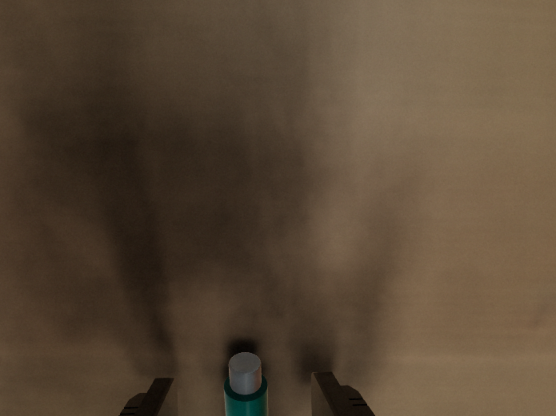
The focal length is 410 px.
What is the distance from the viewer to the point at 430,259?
0.470 ft

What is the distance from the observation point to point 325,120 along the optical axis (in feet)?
0.405

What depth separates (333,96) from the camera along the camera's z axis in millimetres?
121

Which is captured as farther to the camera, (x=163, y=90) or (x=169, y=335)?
(x=169, y=335)

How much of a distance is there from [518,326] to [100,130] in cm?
16.0

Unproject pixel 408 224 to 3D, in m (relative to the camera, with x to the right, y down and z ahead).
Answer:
(0.042, 0.006, 0.138)

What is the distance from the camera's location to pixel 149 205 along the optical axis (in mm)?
128

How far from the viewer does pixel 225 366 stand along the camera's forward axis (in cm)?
15.2

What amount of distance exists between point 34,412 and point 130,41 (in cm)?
14.3

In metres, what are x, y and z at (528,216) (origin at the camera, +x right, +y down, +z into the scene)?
(0.081, 0.003, 0.140)

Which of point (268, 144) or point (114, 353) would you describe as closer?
point (268, 144)

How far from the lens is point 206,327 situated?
146mm

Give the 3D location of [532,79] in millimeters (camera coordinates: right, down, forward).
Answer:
(72, -36, 125)

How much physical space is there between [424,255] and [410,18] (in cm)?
7.3

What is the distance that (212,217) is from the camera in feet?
0.430

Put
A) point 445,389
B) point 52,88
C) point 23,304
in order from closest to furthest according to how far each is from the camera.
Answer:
point 52,88, point 23,304, point 445,389

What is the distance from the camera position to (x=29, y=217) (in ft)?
0.413

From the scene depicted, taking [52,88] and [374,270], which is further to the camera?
[374,270]

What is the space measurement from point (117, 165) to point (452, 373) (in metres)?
0.145

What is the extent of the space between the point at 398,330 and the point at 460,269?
31 mm

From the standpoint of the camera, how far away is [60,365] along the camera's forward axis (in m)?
0.146

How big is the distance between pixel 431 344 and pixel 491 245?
0.043m

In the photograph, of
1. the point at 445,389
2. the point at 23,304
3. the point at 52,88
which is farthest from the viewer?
the point at 445,389
